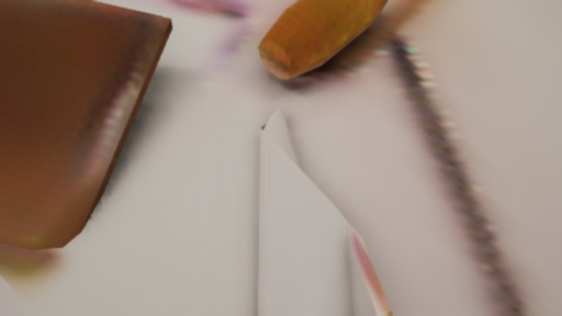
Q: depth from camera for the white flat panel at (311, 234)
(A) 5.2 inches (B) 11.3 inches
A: (B)
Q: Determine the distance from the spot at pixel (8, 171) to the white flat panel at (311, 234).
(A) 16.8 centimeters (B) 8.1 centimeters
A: (A)
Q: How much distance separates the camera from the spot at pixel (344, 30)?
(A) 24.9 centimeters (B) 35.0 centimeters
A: (B)
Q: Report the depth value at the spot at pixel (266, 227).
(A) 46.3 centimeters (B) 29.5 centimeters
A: (B)
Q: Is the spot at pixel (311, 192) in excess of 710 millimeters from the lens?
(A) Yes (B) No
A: (B)
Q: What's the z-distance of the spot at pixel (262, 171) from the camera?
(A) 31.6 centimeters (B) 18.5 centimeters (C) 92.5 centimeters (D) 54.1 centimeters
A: (A)
